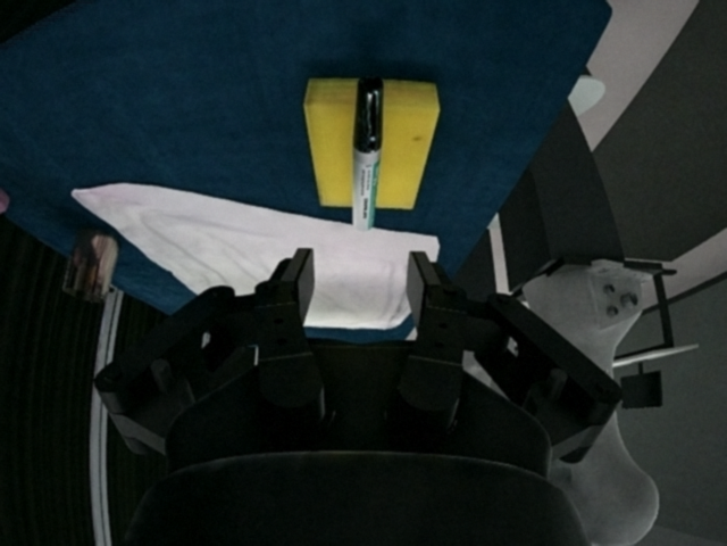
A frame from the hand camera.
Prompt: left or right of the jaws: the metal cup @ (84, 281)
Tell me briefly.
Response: left

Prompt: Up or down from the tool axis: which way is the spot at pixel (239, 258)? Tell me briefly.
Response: It's down in the gripper's frame.

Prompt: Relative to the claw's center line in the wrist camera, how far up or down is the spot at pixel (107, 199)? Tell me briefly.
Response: Approximately 19 mm up.

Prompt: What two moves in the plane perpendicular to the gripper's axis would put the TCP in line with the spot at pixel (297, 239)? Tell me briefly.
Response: Move 68 mm left and 50 mm down.

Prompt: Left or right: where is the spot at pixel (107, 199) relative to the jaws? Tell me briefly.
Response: My answer: left.

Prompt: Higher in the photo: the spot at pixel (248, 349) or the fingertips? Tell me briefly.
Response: The fingertips are higher in the photo.

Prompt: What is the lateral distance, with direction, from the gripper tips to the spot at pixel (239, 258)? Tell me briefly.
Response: From here, 151 mm left.

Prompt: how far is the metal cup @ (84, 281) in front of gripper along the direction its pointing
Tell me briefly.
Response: About 129 mm.

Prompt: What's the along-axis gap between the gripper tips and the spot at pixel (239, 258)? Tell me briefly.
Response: Approximately 231 mm.

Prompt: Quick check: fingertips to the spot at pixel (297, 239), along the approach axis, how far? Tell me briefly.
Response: The spot at pixel (297, 239): 192 mm.

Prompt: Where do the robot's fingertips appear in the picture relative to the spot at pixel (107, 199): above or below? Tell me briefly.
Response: The robot's fingertips appear below the spot at pixel (107, 199) in the picture.

